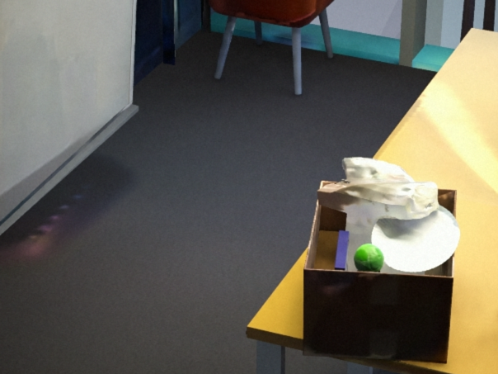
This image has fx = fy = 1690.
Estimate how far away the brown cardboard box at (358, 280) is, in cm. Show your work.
True size: about 37.7 cm
Edges: (303, 277), (452, 287)
Size in the image = sqrt((452 - 303)^2 + (287 - 277)^2) = 149 px
Distance = focal length * true size / size in the image = 1690 * 37.7 / 149 = 427.6 cm
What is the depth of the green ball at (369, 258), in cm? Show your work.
True size: about 7.7 cm
Edges: (353, 258), (384, 258)
Size in the image = 384 - 353 = 31 px
Distance = focal length * true size / size in the image = 1690 * 7.7 / 31 = 419.8 cm
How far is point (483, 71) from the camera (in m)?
6.003
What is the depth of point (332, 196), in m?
4.492
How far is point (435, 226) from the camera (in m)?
4.412
